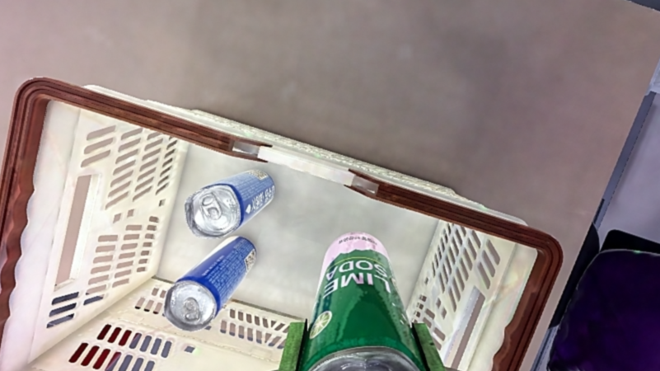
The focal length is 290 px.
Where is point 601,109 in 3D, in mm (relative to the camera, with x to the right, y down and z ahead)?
(370, -104, 372)

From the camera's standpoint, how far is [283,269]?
42.3 centimetres

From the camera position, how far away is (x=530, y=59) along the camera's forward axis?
0.368m

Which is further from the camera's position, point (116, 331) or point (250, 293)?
point (116, 331)

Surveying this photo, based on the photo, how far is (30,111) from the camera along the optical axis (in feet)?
0.655

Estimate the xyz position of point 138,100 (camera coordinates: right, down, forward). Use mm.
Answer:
(-148, -67, 233)

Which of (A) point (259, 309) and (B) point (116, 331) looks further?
(B) point (116, 331)

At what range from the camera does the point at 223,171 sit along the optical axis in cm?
40.5

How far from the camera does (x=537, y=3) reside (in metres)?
0.356

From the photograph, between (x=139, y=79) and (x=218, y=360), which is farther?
(x=139, y=79)

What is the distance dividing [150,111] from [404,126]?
295 millimetres

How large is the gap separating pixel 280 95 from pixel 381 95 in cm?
13.5

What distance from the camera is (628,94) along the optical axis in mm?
368

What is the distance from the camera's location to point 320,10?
37.2 cm

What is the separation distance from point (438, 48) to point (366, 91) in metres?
0.110

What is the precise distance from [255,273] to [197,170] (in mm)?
164

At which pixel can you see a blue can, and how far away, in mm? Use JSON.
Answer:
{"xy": [189, 312], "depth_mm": 296}

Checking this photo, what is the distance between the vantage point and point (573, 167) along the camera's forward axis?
38.7 centimetres
